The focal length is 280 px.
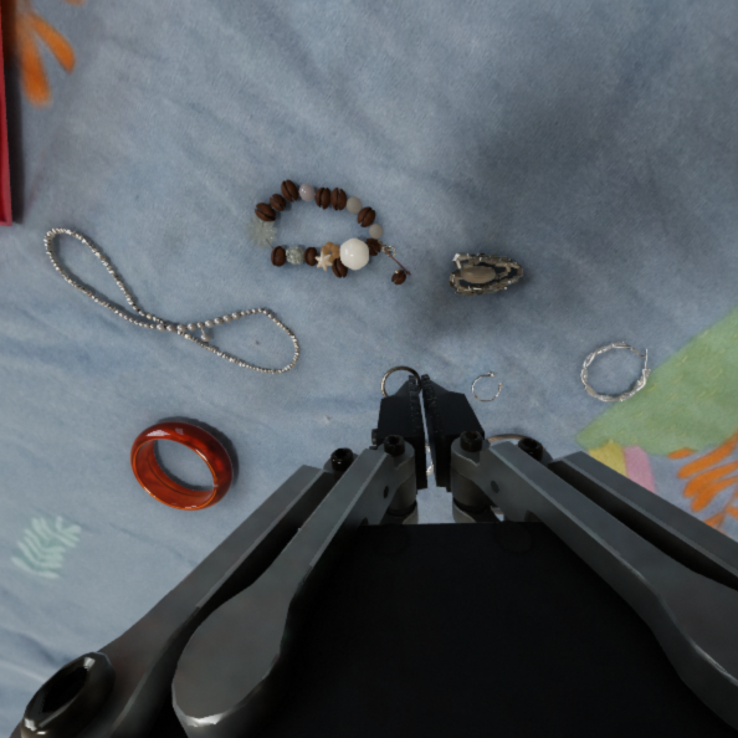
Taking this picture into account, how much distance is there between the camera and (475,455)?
6.7cm

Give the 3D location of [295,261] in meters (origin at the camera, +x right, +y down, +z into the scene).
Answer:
(-0.042, -0.069, 0.169)

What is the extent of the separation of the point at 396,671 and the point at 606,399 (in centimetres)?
21.0

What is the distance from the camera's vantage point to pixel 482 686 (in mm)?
32

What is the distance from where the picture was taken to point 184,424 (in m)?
0.22

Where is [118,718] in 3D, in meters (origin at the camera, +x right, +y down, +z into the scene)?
(-0.022, 0.031, 0.030)

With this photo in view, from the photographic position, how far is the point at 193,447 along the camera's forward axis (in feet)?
0.70

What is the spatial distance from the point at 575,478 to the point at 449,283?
14.6 centimetres

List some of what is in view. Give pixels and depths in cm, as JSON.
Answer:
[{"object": "silver beaded necklace", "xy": [162, 328], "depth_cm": 19.4}, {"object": "silver metal jewelry", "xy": [470, 273], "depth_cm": 15.8}, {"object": "brown beaded bracelet", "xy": [265, 219], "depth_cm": 16.4}, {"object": "silver twisted hoop", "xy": [601, 349], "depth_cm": 16.4}, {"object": "reddish-brown bangle", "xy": [144, 467], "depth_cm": 23.8}]

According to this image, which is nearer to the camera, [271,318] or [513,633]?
[513,633]

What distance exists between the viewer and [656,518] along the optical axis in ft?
0.12

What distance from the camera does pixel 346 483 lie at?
5.4 cm

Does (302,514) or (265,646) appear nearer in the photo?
(265,646)

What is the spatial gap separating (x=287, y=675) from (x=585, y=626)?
3.5 cm

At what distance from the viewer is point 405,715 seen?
0.03 meters

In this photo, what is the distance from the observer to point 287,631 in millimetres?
34

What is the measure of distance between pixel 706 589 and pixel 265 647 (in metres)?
0.05

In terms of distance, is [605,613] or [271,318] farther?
[271,318]
